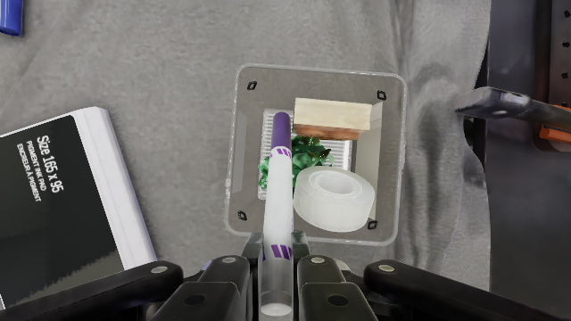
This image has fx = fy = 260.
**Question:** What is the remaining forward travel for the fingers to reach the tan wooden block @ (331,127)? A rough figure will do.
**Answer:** That'd be 5 centimetres.

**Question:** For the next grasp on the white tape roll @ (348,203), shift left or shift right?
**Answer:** My answer: right.

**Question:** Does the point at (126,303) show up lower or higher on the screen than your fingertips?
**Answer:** In the camera image, the point at (126,303) appears lower than the fingertips.

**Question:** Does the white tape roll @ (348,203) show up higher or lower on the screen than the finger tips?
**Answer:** In the picture, the white tape roll @ (348,203) appears higher than the finger tips.

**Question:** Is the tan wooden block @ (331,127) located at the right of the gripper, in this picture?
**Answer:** yes

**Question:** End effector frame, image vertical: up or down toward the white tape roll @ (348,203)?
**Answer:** Move up in the image.

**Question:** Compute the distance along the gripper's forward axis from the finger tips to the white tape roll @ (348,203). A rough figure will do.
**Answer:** Looks like 3 centimetres.

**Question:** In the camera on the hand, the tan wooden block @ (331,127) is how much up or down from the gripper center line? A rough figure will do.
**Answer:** Around 7 centimetres up, I think.

